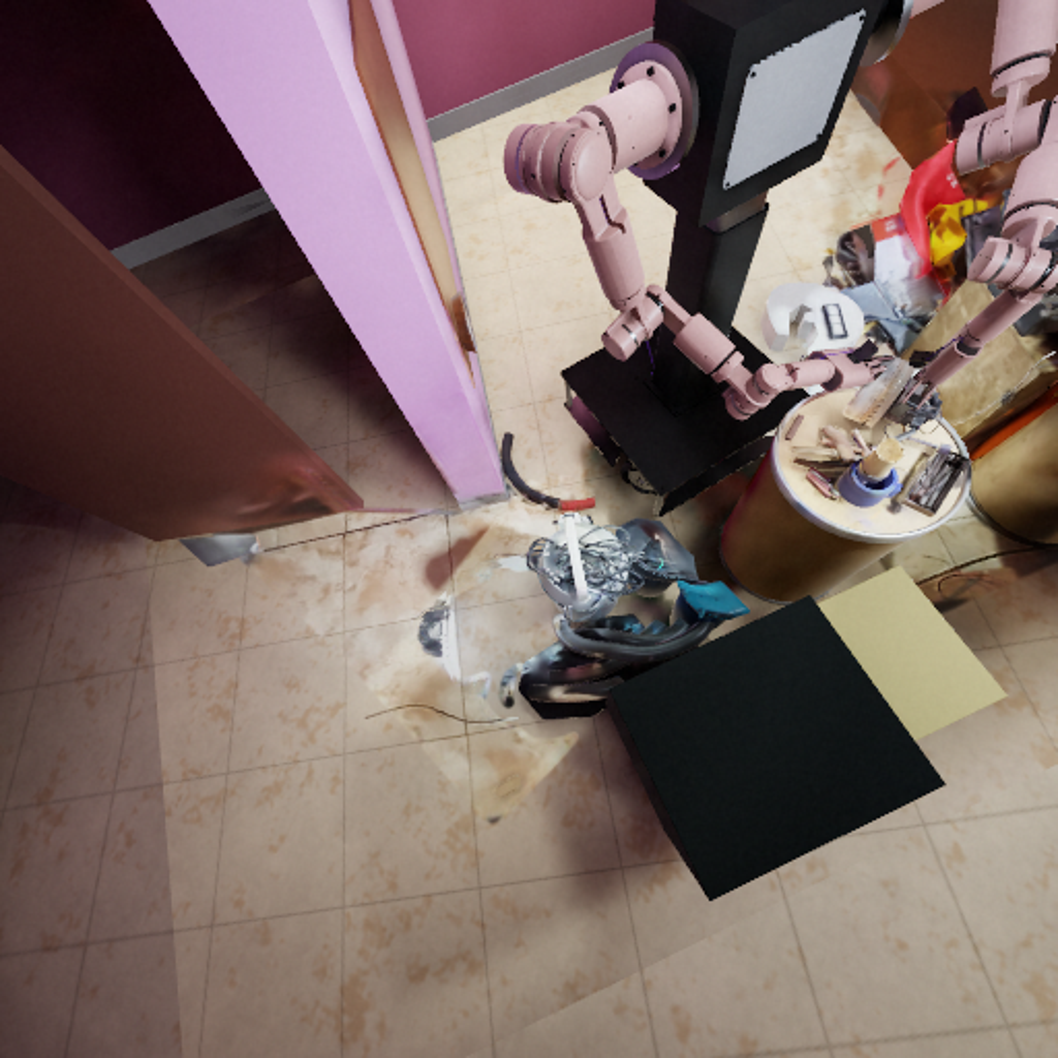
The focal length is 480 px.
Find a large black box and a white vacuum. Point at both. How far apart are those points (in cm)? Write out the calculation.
Large black box: at (740, 718), depth ≈ 87.4 cm
White vacuum: at (571, 592), depth ≈ 131.1 cm
Difference in the image plane ≈ 32.1 cm
Depth difference = 131.1 - 87.4 = 43.7 cm
Straight-line distance = sqrt(difference in the image plane^2 + depth difference^2) = sqrt(32.1^2 + 43.7^2) = 54.2 cm
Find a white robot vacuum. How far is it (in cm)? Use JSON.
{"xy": [778, 317], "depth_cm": 186.5}
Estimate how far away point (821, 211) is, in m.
2.173
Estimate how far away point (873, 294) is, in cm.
182.6
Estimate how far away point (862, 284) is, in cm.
191.9
